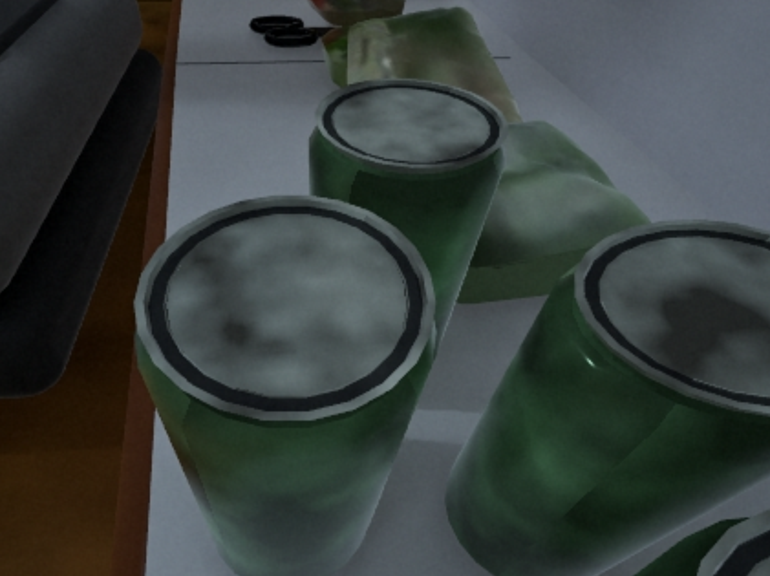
- which one is more distant the black scissors or the green can at <251, 311>
Answer in a sentence.
- That would be the black scissors.
- From the camera, how far is the dark snack package at <379, 2> in centimetres? A rough figure will do. Tell me briefly.
- Depth: 46 centimeters.
- Tell me if the green can at <251, 311> is wider than 9 centimeters.
- no
- what length is the green can at <251, 311>
Answer in centimetres. A rough figure will do. Answer in a sentence.
- It measures roughly 9 centimeters.
